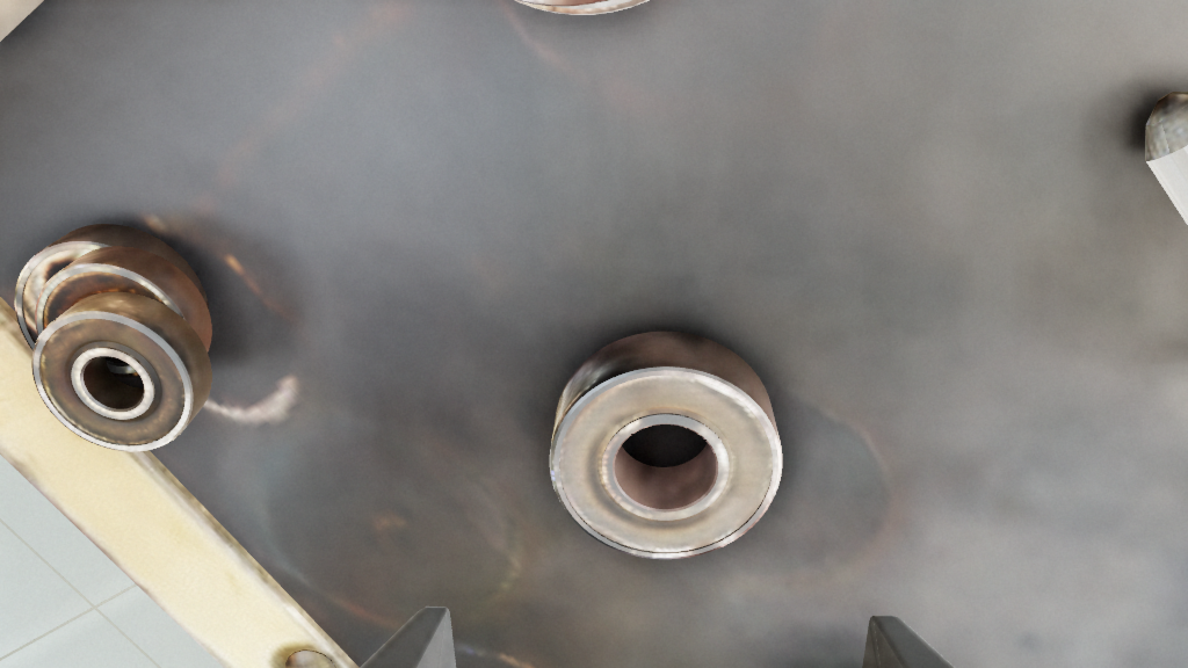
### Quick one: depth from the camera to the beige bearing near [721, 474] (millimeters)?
140 mm

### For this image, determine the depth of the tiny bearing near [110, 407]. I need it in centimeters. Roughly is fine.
13 cm

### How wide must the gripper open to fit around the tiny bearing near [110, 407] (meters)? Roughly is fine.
0.02 m

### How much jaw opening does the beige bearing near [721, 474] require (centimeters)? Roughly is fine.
3 cm

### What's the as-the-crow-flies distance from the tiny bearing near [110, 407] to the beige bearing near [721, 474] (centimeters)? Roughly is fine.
9 cm

